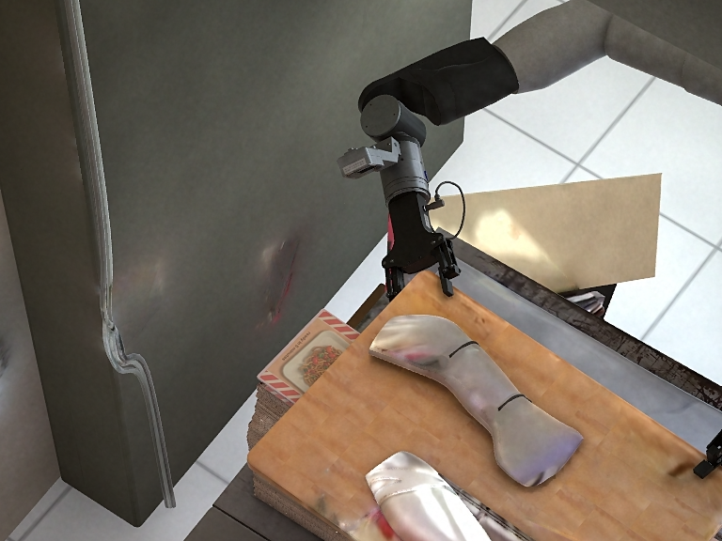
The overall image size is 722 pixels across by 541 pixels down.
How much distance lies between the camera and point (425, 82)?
3104 mm

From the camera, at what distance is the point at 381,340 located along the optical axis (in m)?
2.893

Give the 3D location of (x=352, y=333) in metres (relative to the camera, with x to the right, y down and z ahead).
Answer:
(-0.011, 0.078, 2.970)

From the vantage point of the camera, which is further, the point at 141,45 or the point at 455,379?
the point at 141,45

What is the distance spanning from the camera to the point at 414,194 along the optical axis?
3.024 meters

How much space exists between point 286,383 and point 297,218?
103.3 centimetres

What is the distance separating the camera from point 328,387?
289.6 cm

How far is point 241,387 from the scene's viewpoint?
4.112m

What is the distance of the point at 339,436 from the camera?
2860mm

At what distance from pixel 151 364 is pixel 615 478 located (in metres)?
1.095

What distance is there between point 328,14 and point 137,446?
0.764 m

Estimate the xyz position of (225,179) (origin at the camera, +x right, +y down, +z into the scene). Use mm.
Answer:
(-203, -135, 3601)

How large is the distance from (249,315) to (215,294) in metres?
0.183

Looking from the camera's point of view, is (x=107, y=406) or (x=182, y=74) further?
(x=107, y=406)

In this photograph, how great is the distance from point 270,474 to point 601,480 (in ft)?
1.271

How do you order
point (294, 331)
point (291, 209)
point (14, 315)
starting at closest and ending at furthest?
1. point (14, 315)
2. point (291, 209)
3. point (294, 331)

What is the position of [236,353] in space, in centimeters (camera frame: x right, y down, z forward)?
(-20.7, 13.8, 401.1)

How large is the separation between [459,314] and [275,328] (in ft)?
3.926

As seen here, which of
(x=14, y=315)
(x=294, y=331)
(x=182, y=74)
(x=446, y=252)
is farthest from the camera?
(x=294, y=331)

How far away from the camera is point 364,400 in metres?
2.885

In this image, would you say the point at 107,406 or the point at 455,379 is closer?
the point at 455,379

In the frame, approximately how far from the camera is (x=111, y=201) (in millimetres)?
3299

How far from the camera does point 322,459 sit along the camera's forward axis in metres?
2.843
